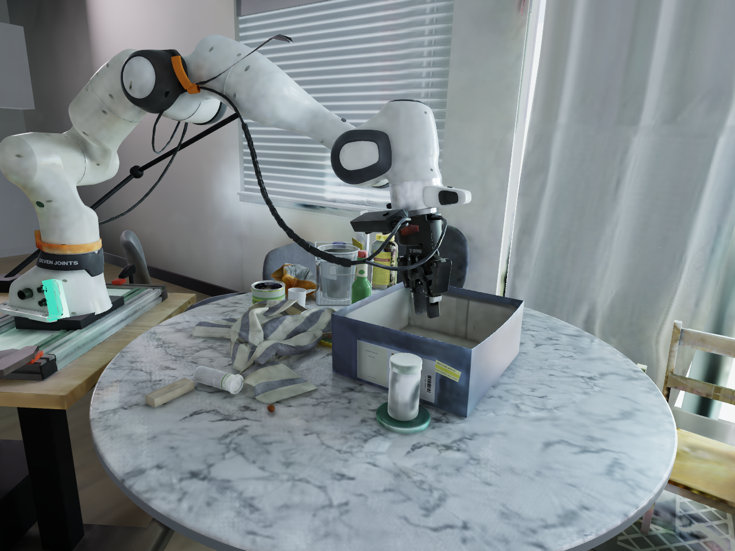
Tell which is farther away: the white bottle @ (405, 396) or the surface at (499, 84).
In this photo, of the white bottle @ (405, 396) and the surface at (499, 84), the more distant one is the surface at (499, 84).
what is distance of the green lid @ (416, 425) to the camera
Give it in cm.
The green lid @ (416, 425) has a depth from the camera of 71.5 centimeters.
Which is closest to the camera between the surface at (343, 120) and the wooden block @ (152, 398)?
Of the surface at (343, 120) and the wooden block @ (152, 398), the one in front from the camera's view is the wooden block @ (152, 398).
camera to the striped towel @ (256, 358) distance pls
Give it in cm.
The distance between the lens and the striped towel @ (256, 358) is 83.9 centimeters.
